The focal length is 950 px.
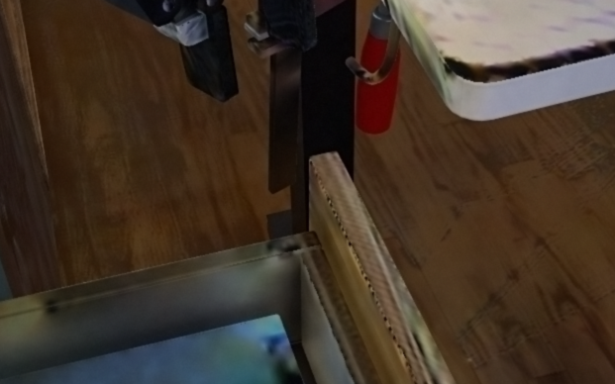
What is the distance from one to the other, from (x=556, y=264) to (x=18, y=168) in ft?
2.64

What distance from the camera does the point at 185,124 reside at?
161.7 cm

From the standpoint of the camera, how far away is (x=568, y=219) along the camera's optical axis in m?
1.46

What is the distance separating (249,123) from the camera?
1618mm

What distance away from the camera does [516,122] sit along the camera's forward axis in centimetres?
161.6

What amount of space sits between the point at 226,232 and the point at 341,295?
0.97 metres

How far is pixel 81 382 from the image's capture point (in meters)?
0.48

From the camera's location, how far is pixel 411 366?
415 millimetres

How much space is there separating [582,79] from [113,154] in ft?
4.12

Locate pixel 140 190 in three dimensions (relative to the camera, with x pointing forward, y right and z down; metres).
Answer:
(1.503, -0.267, -0.002)

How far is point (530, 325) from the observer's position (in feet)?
4.33

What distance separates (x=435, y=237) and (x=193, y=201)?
0.37 meters

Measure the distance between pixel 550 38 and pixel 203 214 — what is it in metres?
1.11

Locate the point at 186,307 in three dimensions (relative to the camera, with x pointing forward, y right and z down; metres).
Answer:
(0.509, -0.065, 0.062)

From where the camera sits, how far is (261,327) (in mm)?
506

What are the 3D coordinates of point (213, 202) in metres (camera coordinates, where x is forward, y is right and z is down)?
(1.484, -0.148, 0.016)

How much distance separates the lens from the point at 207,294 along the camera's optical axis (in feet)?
1.66
